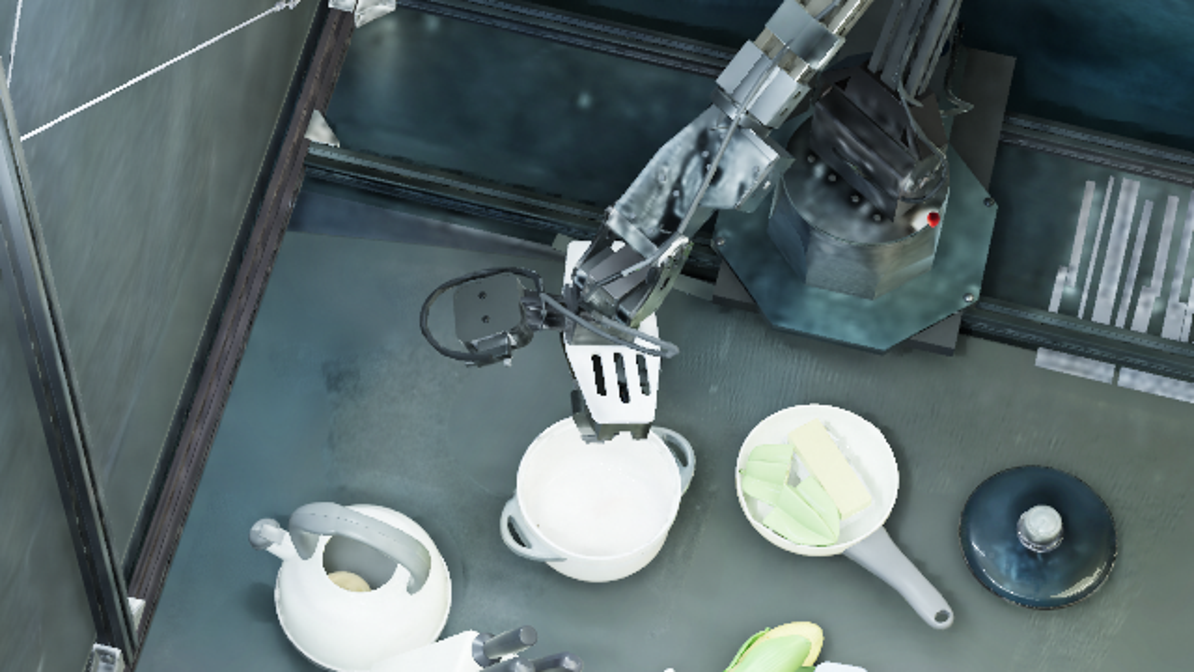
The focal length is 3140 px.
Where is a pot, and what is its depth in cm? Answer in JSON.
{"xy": [618, 527], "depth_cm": 226.8}
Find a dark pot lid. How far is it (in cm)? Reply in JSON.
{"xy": [1027, 534], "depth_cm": 225.4}
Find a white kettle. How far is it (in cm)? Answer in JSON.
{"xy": [379, 631], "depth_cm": 216.9}
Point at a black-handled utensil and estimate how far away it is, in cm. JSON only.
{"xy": [484, 656], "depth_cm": 207.2}
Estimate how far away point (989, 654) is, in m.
2.231
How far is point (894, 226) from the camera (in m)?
2.281
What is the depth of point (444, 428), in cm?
230.6
